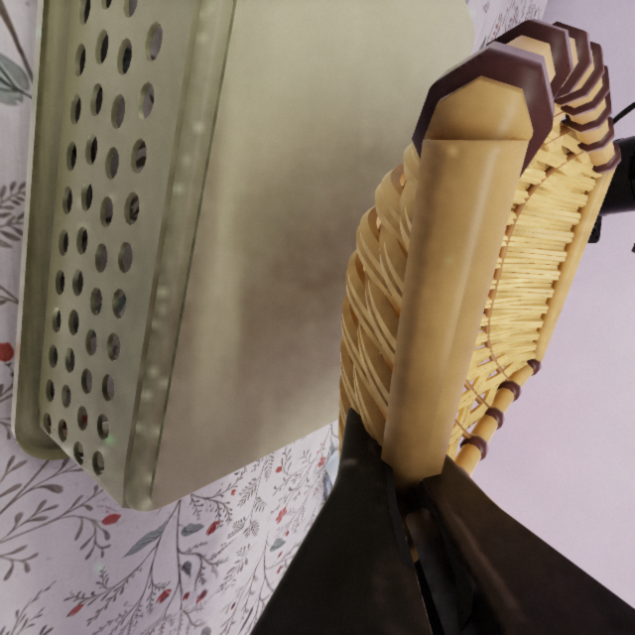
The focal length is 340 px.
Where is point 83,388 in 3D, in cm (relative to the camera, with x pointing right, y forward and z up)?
(-8.9, 12.9, -2.7)

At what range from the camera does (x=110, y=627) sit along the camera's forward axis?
9.46 inches

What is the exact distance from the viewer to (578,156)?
0.476 ft

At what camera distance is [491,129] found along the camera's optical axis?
3.2 centimetres

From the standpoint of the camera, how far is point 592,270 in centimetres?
55.2

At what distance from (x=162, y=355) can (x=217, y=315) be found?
0.022m

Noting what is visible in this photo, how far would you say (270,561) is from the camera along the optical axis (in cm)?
41.1

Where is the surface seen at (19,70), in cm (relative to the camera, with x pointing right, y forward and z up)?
(-10.4, 11.8, 8.6)

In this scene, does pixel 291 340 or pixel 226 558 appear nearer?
pixel 291 340

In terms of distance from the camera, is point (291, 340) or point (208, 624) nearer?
point (291, 340)

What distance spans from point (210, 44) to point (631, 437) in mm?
753

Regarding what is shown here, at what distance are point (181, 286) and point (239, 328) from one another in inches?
1.16

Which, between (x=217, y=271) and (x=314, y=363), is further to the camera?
(x=314, y=363)

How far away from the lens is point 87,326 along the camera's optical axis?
0.124m

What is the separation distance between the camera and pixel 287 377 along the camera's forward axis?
0.529ft

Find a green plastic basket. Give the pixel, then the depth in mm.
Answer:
(304, 94), 114 mm

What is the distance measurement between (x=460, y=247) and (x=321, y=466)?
0.451 m

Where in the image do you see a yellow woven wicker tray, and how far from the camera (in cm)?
(494, 130), 3.2 cm

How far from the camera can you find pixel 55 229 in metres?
0.136
